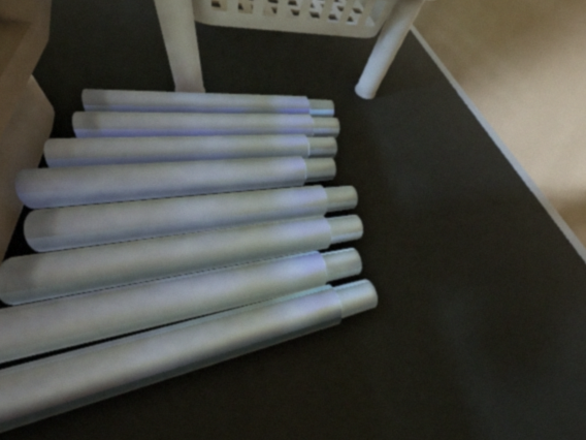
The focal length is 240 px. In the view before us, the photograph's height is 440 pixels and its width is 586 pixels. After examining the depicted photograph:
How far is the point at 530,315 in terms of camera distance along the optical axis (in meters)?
0.14

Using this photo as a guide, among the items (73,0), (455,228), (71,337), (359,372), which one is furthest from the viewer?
(73,0)

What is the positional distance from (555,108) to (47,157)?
0.35 metres

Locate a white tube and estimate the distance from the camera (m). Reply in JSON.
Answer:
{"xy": [9, 403], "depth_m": 0.079}

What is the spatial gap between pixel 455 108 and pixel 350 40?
12.9cm

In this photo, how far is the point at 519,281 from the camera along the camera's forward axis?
151 millimetres

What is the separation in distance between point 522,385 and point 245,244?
0.519 feet

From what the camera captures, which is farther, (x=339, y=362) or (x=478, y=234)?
(x=478, y=234)

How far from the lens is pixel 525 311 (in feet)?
0.47

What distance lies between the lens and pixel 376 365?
116 mm

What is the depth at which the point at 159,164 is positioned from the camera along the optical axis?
4.81 inches

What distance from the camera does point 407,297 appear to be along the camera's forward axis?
133 millimetres

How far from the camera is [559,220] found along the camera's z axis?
7.21 inches

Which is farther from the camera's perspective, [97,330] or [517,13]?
[517,13]

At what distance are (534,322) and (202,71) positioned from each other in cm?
27.5

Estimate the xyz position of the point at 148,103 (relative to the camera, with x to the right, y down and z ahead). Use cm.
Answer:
(-8.0, -6.6, 13.9)

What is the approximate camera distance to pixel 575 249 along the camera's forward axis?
17.3cm

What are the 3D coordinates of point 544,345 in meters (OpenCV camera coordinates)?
(0.144, 0.071, 0.135)
